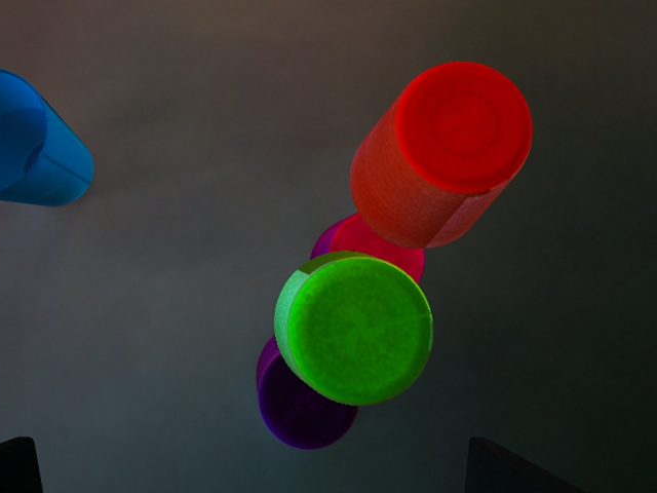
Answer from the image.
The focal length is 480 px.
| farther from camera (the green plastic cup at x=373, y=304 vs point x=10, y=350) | point x=10, y=350 |
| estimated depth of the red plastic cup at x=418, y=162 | 7 inches |
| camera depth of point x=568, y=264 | 14 inches |
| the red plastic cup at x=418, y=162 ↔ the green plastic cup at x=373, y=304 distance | 2 inches |
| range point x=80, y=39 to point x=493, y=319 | 15 inches |
